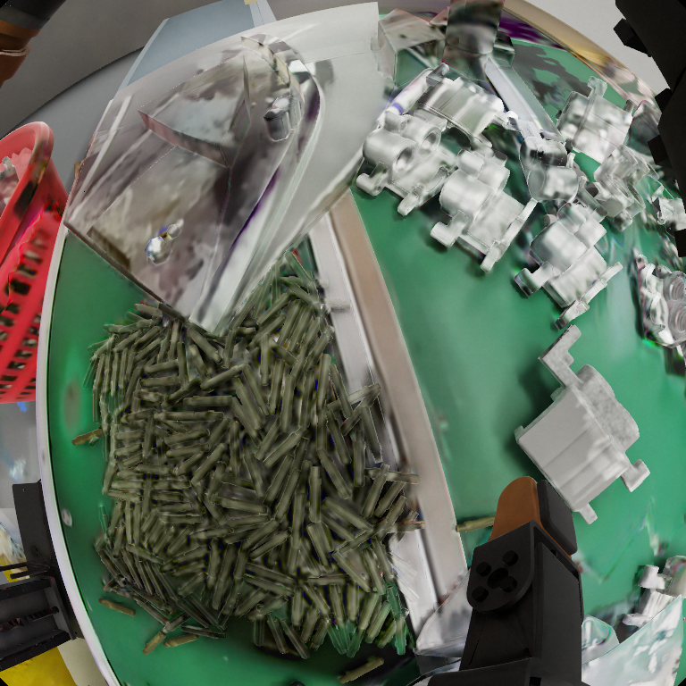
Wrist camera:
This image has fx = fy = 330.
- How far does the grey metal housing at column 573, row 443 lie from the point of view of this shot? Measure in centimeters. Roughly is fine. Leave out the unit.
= 15
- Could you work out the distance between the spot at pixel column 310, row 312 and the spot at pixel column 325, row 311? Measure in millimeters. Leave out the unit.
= 9
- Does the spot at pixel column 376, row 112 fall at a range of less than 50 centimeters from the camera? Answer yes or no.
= yes
